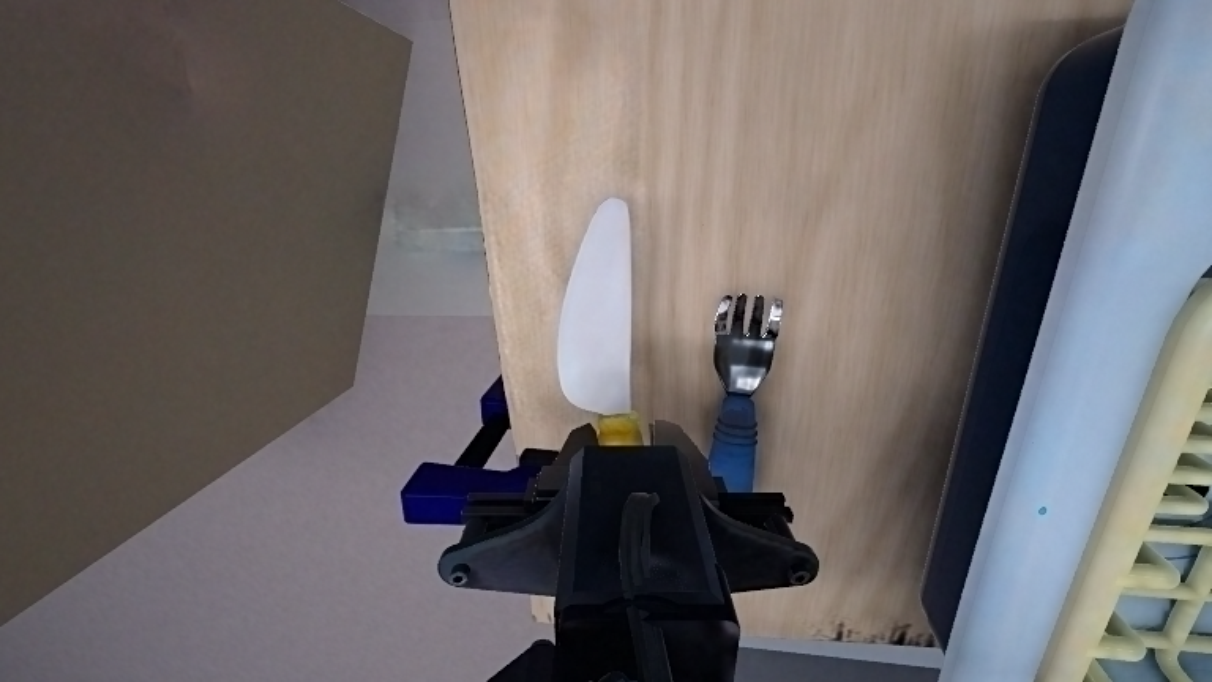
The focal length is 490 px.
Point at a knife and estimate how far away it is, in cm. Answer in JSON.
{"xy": [600, 261], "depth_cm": 16.1}
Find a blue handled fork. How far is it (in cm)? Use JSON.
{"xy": [734, 452], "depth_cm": 20.9}
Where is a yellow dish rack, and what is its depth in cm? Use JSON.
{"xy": [1116, 547], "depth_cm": 12.3}
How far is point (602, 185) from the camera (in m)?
0.197
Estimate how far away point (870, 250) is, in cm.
19.1
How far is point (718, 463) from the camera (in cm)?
21.3
